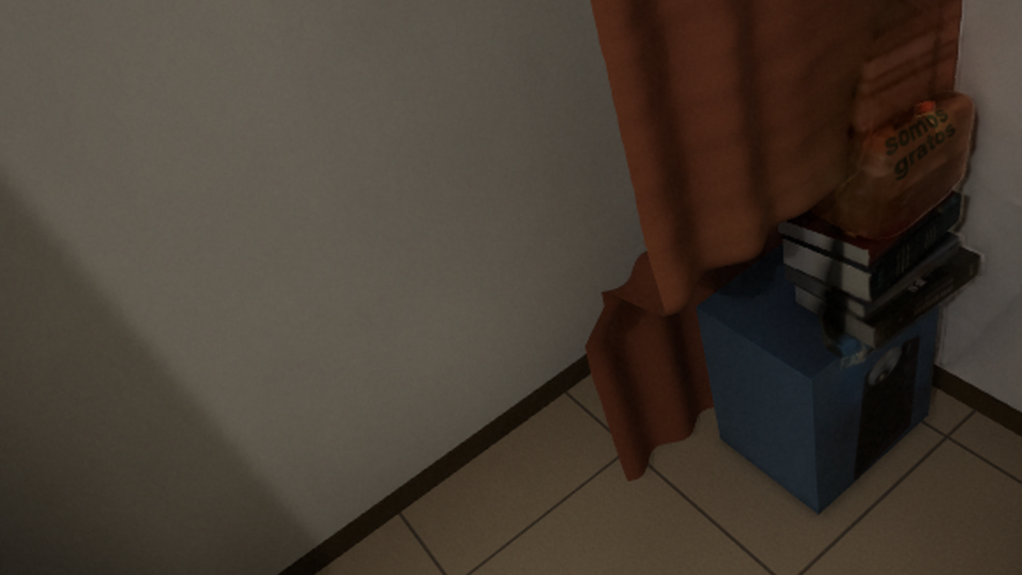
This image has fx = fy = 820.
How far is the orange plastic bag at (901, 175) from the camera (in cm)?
116.8
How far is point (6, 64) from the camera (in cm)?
98.9
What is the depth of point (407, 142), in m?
1.363
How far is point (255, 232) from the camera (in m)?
1.274
